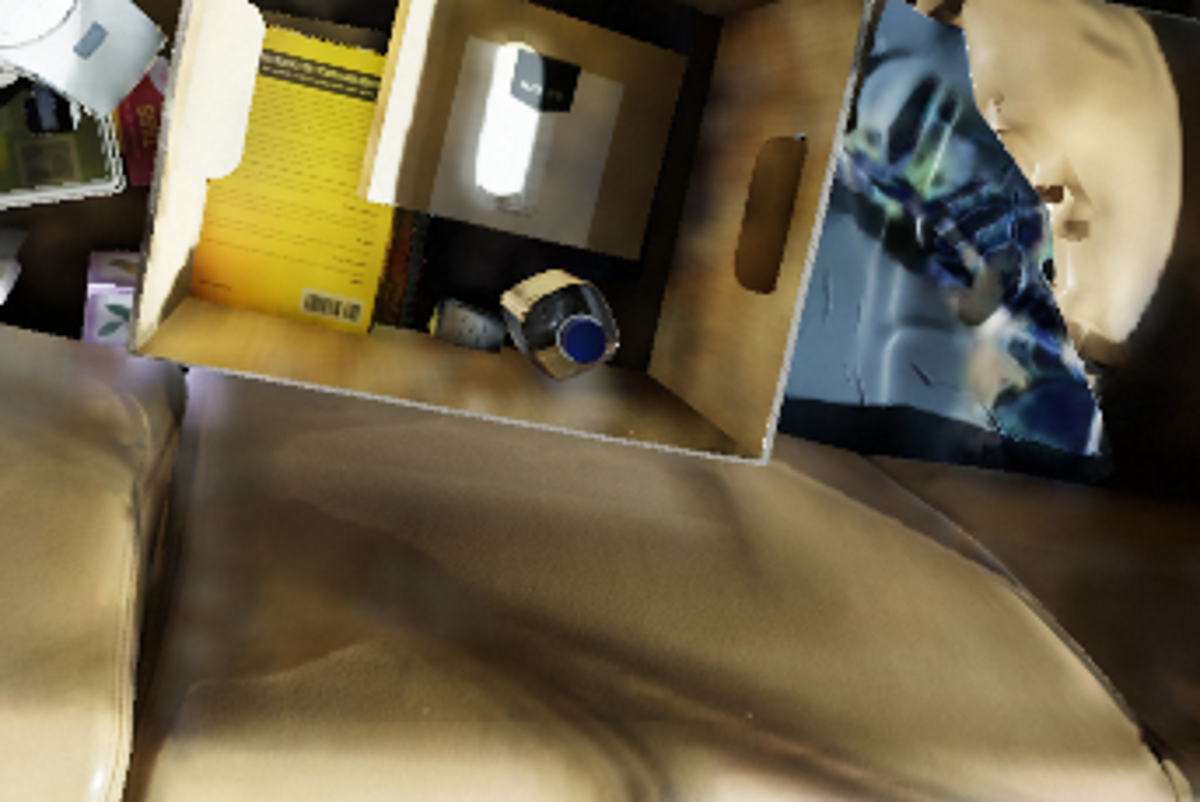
width of the small cardboard box seen at <547, 127> in scene: 15.8 centimetres
camera range to the tan rounded cushion seen at <1163, 162>: 107.1 centimetres
camera range to the open brown box seen at <715, 267>: 82.0 centimetres
camera depth of the small cardboard box seen at <547, 127>: 79.3 centimetres
